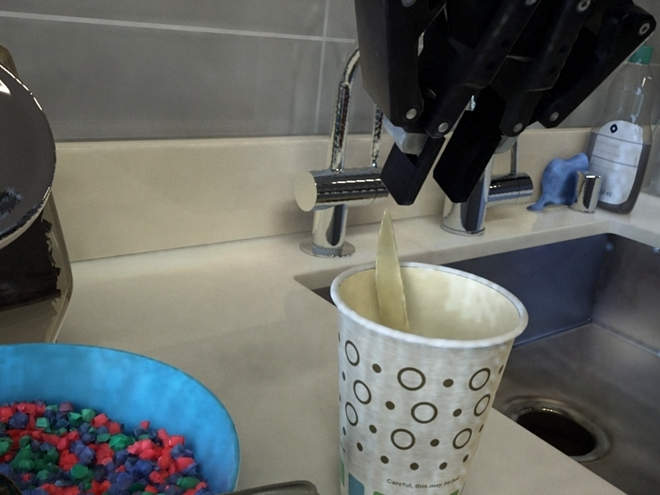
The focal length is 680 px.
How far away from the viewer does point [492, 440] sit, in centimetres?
41
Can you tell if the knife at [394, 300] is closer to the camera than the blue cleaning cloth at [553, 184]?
Yep
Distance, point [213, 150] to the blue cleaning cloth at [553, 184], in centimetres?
53
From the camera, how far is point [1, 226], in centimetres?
34
